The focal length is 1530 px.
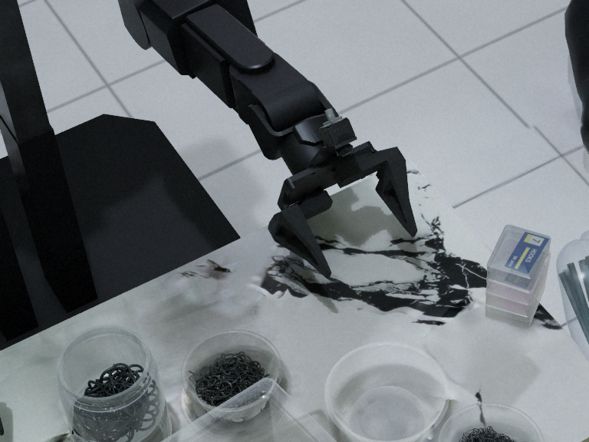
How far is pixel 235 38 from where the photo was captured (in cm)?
164.3

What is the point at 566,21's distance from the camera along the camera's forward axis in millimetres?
2608

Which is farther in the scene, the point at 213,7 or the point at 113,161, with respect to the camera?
the point at 113,161

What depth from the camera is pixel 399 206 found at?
1.58m

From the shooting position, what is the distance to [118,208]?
232.6 centimetres

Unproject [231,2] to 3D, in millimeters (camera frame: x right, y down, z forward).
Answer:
(-71, -247, 1726)

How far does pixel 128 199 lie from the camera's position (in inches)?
91.99

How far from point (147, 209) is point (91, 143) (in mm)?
176

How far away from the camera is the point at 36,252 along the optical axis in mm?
2277

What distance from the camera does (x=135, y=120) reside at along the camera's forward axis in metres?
2.45

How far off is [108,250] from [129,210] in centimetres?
8.2

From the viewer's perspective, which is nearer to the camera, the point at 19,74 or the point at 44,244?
the point at 19,74

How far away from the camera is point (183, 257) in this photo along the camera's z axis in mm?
2253

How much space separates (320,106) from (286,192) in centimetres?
10.5

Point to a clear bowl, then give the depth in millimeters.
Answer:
[240, 338], 1535 millimeters

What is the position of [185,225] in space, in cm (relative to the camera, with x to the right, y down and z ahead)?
(-16.3, 0.6, 229.4)

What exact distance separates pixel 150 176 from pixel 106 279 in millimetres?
208

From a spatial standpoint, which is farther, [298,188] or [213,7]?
[213,7]
